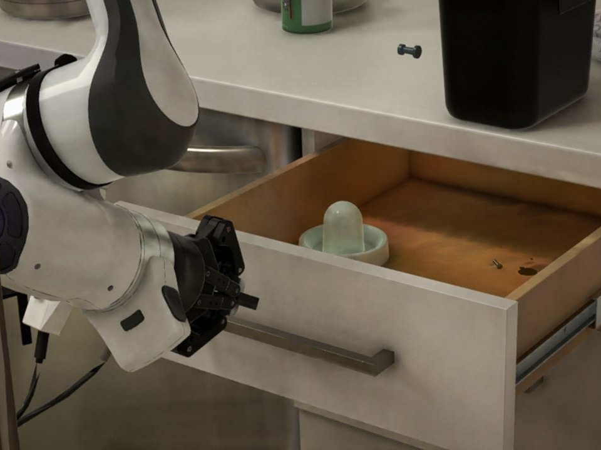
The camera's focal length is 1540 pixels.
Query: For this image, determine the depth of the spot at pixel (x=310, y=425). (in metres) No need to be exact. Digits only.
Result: 1.9
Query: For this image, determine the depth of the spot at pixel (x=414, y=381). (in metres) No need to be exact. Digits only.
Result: 1.4
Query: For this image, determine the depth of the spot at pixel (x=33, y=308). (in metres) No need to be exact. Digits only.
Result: 1.3
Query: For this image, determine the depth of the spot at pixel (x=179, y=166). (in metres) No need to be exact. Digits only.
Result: 1.8
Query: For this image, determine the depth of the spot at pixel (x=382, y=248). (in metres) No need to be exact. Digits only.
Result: 1.7
